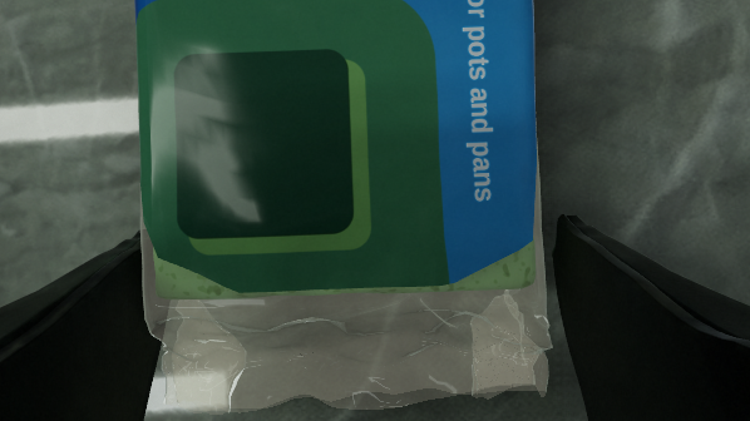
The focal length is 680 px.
Question: Operator question: is pixel x=593, y=127 to the gripper's left in this view? Reply YES or NO.
Answer: NO.

Question: Is pixel x=592, y=14 on the gripper's line, within 3 cm? Reply YES or NO.
Answer: NO.

Question: Should the end effector go left or right so it's aligned with pixel x=710, y=36?
Answer: Right.

